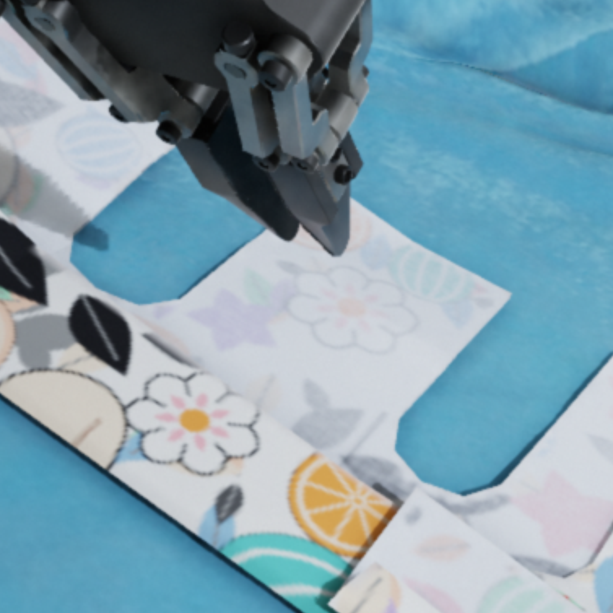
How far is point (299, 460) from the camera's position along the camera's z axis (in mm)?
433

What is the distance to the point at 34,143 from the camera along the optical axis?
0.520m

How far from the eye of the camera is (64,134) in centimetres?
52.8

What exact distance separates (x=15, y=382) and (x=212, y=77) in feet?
0.528

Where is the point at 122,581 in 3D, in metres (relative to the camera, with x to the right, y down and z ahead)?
(-0.052, 0.079, 0.398)

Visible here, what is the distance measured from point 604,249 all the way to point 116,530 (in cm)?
27.0

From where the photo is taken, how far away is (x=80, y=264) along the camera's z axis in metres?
0.496

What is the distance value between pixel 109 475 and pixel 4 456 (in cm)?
3.2

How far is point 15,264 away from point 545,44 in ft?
0.973

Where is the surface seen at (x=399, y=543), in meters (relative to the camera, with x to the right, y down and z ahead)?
(0.028, 0.071, 0.412)

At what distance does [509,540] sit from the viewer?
438 millimetres

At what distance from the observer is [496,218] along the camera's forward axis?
0.585 m

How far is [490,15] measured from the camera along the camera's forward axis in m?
0.647

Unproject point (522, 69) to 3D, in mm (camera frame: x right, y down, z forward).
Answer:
(104, -115, 658)

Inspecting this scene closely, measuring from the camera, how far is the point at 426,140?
2.005 ft

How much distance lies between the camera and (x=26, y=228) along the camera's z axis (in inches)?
19.50

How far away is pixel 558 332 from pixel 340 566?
169mm
